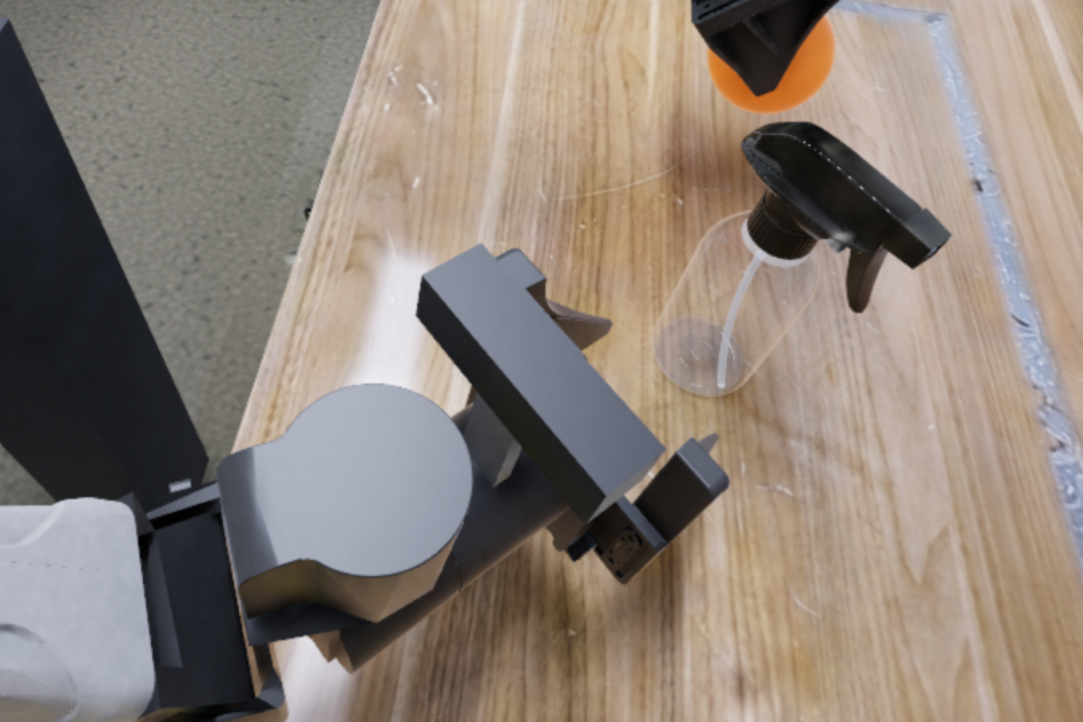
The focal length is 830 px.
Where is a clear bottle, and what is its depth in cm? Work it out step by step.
Location: (737, 332)
Opposite edges: (680, 277), (781, 337)
Size in the image = √((781 - 680)² + (337 - 277)²) = 117 px
Actual size ≈ 5.8 cm
Depth = focal length × actual size / size in the image = 830 × 5.8 / 117 = 41.1 cm
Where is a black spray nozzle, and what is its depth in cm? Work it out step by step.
Location: (836, 198)
Opposite edges: (741, 146), (883, 261)
Size in the image = √((883 - 741)² + (261 - 146)²) = 183 px
Actual size ≈ 7.7 cm
Depth = focal length × actual size / size in the image = 830 × 7.7 / 183 = 34.9 cm
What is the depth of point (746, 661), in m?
0.399
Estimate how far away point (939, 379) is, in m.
0.498
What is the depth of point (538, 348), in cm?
26.1
